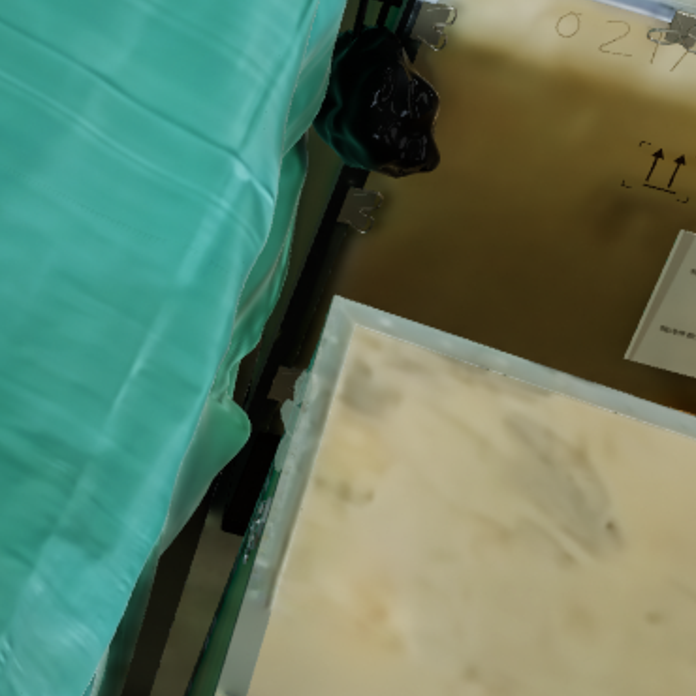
Along the camera's viewing axis, the black plastic bag seen at (367,85) is 4.20 m out.
The distance separating the surface at (49,326) and the black plastic bag seen at (367,85) is roughly 0.58 m.
Looking through the camera, the surface at (160,243) is about 3.75 m away.
Measured point to point, the surface at (160,243) and the surface at (422,333) are 0.25 m apart.
Looking through the camera, the surface at (422,333) is about 3.92 m away.
The camera's distance to the surface at (587,277) comes out to 4.40 m.
